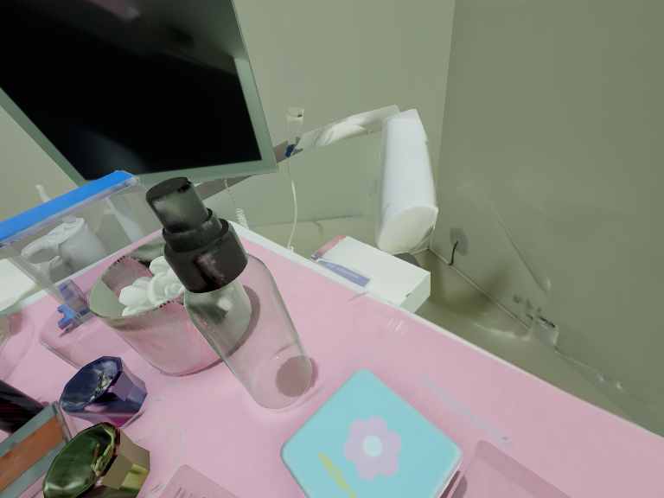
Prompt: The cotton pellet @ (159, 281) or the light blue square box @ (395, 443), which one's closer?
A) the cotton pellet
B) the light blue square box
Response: B)

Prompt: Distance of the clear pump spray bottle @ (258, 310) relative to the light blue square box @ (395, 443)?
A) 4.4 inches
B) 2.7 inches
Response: B)

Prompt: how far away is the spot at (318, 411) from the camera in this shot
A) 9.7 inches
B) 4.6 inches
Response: B)

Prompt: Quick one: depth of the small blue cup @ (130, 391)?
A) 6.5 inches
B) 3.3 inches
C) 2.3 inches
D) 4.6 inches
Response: A)

